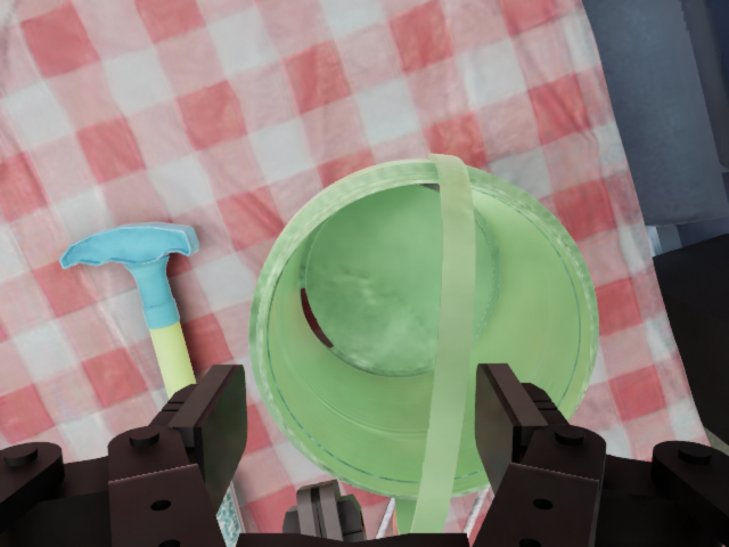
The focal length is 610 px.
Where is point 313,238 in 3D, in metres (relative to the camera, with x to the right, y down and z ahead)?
(-0.029, -0.020, 0.358)

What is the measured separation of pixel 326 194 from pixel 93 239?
16.8 centimetres

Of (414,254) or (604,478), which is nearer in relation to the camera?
(604,478)

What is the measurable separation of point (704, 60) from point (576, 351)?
1.171ft

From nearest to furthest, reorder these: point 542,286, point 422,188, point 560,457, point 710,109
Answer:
point 560,457
point 542,286
point 422,188
point 710,109

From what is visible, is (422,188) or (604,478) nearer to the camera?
(604,478)

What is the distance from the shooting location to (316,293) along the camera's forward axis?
1.190ft

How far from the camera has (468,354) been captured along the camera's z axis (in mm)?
180

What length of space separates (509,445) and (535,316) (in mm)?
204

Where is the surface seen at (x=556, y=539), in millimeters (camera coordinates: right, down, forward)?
(22, 31, 71)

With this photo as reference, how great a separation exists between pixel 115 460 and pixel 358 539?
0.445 ft

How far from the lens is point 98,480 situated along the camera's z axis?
10.3cm

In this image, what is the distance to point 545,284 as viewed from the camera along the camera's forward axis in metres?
0.296

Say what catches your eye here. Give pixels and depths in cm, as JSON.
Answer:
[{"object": "toy water gun", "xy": [131, 243], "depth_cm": 34.0}, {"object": "light green bucket", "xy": [382, 234], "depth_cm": 35.7}]

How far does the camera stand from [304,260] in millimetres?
360

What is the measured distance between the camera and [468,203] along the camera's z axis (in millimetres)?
195

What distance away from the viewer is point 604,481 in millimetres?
102

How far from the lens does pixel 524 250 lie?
309 mm
